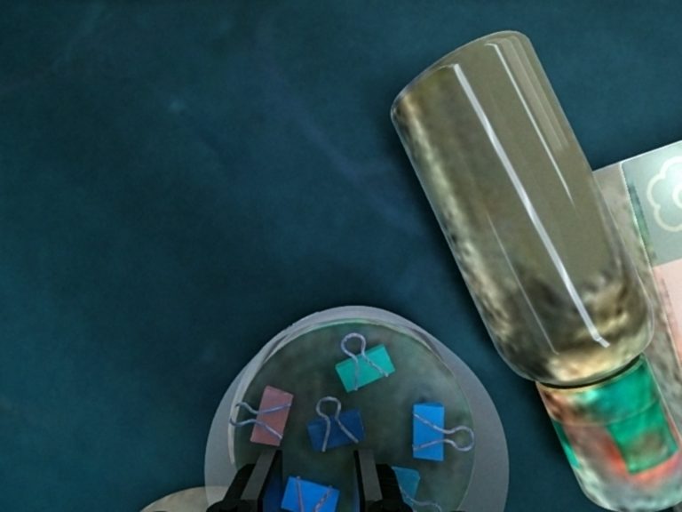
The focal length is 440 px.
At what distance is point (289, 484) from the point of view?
0.160m

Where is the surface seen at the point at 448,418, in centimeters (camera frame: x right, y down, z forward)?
(4.0, 6.0, 16.4)

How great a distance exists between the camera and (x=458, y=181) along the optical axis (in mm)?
163

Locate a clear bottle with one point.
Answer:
(487, 132)

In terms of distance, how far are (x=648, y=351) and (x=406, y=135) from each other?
0.459 feet

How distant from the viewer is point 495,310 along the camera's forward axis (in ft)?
0.561

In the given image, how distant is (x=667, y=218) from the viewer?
176 mm

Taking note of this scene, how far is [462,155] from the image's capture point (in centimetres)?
16.0

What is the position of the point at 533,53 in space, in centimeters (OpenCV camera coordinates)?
(7.1, -7.4, 16.3)

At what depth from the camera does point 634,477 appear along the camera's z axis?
0.163 m

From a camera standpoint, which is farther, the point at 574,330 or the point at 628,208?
the point at 628,208

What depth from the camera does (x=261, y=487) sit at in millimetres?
134

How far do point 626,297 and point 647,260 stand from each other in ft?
0.109

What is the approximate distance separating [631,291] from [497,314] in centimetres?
4.6

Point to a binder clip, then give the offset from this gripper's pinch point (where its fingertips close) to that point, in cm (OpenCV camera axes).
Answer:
[302, 490], offset (-0.5, 0.3, 0.3)

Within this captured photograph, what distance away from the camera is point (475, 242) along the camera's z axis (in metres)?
0.167

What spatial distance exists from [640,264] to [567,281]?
5.2 centimetres

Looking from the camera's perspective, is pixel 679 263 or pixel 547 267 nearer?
pixel 547 267
